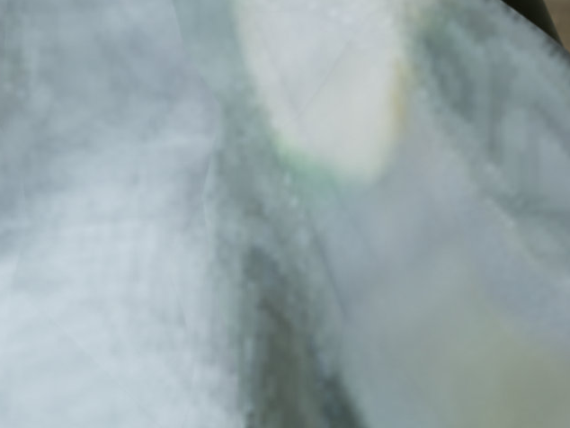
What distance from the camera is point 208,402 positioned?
0.649 m

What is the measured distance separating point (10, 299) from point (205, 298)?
0.038 metres

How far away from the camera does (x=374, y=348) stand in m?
0.704

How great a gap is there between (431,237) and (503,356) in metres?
0.028

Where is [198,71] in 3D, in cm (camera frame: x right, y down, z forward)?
(-1.8, -3.0, 71.2)

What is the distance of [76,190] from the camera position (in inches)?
27.33

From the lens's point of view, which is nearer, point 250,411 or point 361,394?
point 250,411

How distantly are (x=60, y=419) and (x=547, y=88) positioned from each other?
14.4 centimetres

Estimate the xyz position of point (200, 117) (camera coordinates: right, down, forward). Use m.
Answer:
(-0.018, -0.020, 0.705)

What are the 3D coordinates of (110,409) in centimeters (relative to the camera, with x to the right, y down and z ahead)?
(-3.3, 3.7, 64.9)

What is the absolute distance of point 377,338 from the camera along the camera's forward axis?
704 millimetres

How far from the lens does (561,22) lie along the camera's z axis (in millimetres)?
1364

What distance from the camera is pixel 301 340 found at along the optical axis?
0.696 meters

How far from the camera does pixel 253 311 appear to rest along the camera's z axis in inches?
26.74

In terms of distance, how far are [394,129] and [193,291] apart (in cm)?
6.2

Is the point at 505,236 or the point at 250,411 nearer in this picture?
the point at 250,411

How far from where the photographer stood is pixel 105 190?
0.693 m

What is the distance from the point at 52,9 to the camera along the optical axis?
719mm

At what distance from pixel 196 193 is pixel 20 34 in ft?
0.177
